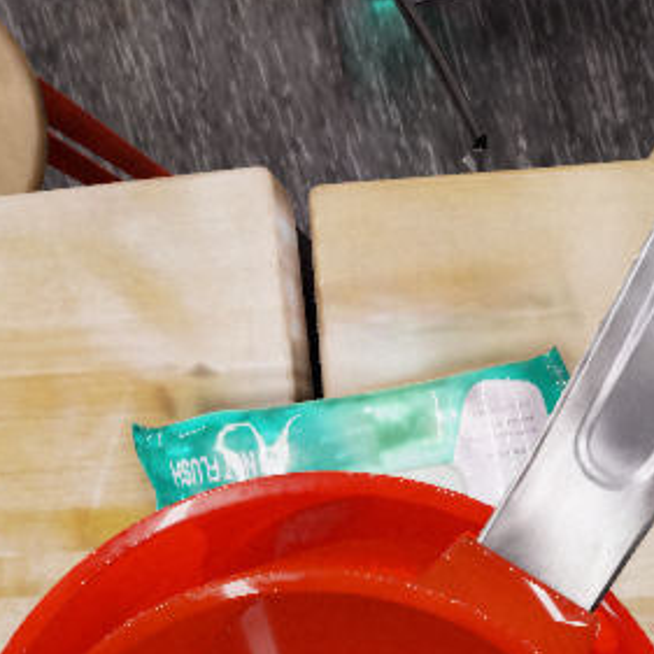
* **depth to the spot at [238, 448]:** 12.4 in
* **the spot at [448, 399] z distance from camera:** 11.4 in
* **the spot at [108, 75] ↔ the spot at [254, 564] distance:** 65.9 in
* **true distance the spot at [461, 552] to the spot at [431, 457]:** 9.9 in
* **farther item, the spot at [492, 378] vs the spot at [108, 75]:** the spot at [108, 75]
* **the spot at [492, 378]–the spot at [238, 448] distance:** 5.3 in
